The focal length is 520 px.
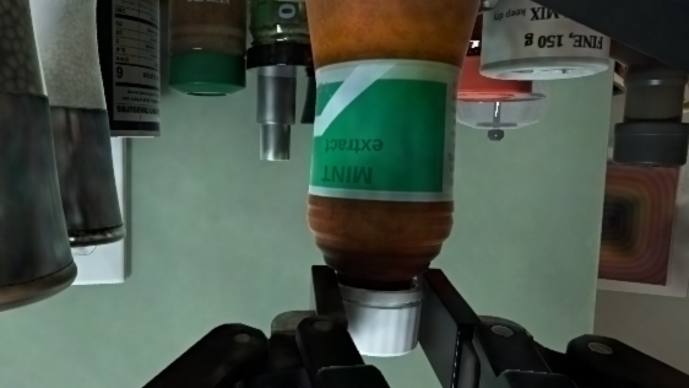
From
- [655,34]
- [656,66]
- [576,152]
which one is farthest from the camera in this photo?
[576,152]

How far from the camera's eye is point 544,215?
50.9cm

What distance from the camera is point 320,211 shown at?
5.98 inches

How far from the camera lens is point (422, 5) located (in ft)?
0.455

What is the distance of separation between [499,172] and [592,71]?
25.2 centimetres

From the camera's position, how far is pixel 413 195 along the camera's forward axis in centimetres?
14.4

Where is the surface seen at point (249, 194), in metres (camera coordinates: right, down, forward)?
(-0.076, 0.000, 0.397)

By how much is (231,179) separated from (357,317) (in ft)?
0.847

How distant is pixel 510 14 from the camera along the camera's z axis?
8.93 inches

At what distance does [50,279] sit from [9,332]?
26.2cm

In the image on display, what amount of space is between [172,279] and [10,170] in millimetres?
265

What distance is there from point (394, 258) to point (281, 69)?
6.09 inches

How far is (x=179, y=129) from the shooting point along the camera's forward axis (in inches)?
14.58

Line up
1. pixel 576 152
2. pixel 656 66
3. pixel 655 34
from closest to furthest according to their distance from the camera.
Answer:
pixel 655 34, pixel 656 66, pixel 576 152

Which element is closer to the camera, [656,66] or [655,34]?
[655,34]

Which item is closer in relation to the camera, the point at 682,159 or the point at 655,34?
the point at 655,34

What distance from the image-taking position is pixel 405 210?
0.471 ft

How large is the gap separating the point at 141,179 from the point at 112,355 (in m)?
0.134

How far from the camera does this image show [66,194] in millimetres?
192

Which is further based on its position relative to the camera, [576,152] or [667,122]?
[576,152]

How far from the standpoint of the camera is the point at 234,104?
1.263 ft

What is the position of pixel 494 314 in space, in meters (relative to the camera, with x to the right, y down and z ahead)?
(0.130, 0.108, 0.499)

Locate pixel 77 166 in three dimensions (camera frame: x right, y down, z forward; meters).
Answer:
(-0.109, -0.011, 0.196)
